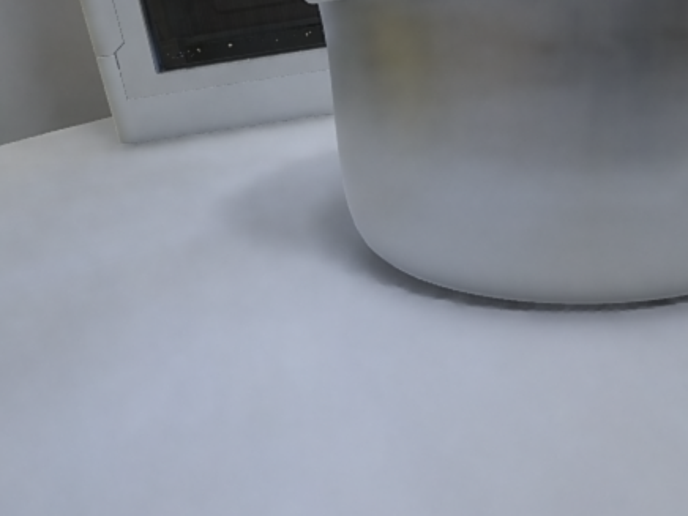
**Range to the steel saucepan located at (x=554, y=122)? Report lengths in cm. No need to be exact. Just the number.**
12

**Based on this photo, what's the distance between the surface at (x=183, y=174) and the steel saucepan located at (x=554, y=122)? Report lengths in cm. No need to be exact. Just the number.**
24

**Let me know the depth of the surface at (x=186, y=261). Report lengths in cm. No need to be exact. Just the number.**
20

